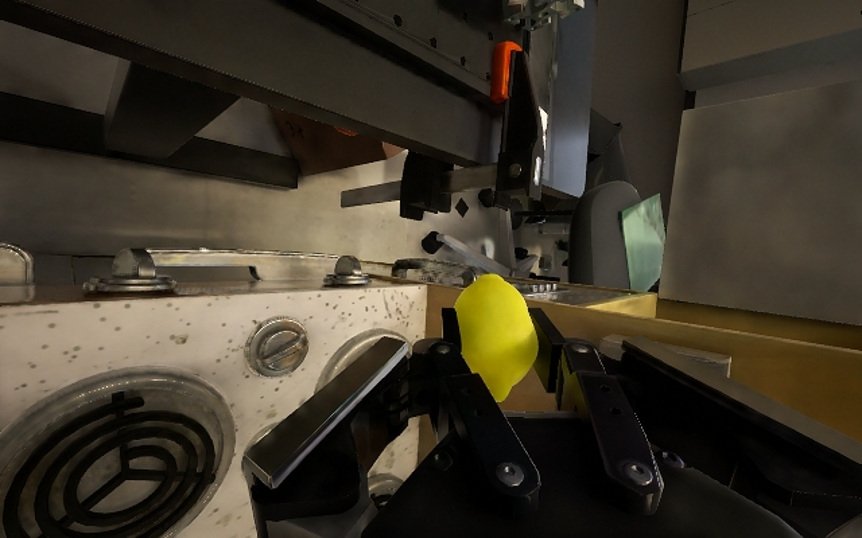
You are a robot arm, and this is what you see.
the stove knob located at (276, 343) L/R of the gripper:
Left
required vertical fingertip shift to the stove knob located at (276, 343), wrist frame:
0.073 m down
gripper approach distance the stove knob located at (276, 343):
0.108 m
